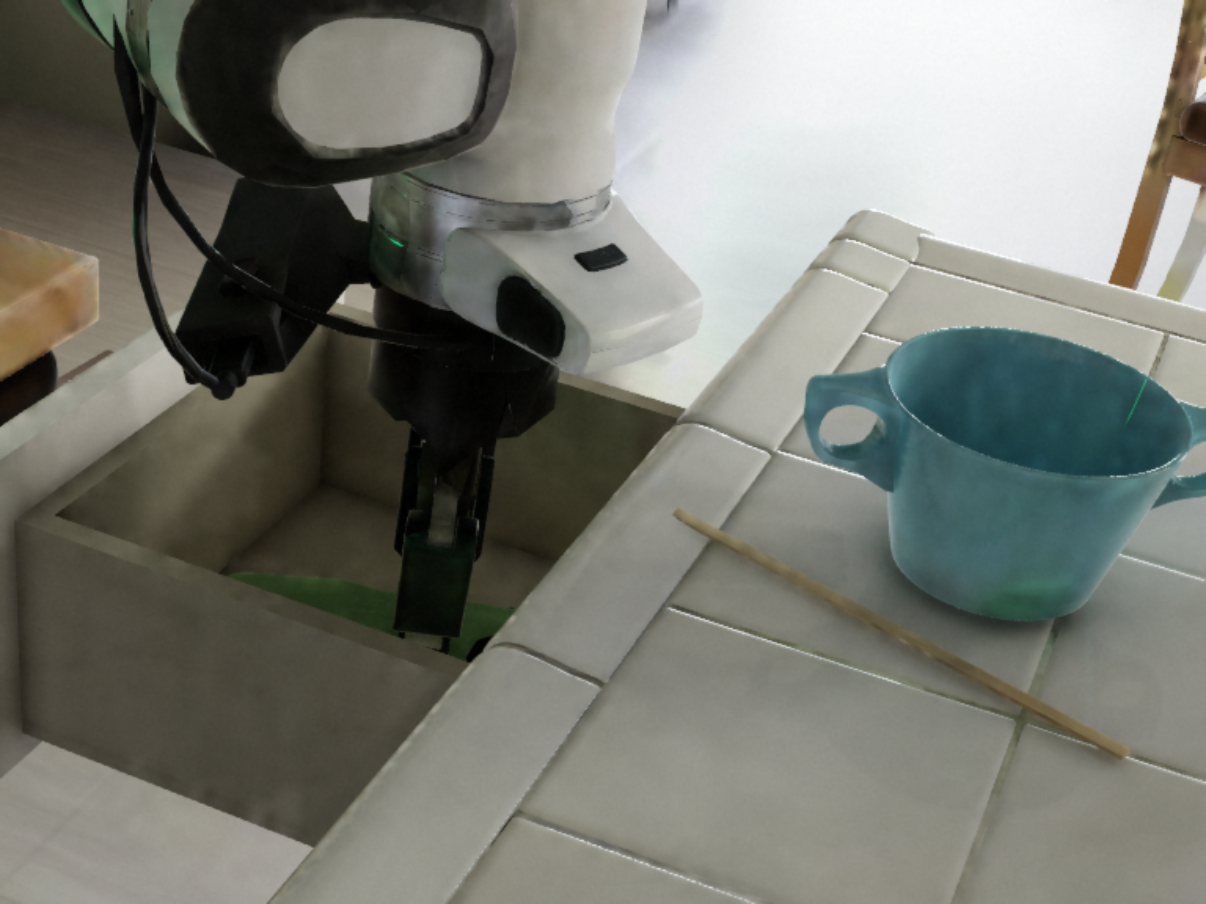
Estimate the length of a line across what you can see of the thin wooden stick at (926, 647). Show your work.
Physical span ≈ 16.5 cm
Opposite edges: (673, 512), (1127, 755)
Span in pixels = √((1127 − 673)² + (755 − 512)²) = 515 px
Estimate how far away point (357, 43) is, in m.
0.60
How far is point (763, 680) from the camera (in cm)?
57.2
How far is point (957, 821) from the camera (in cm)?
52.7
